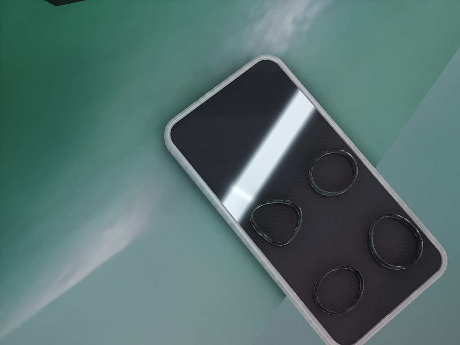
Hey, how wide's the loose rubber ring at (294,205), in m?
about 0.03 metres

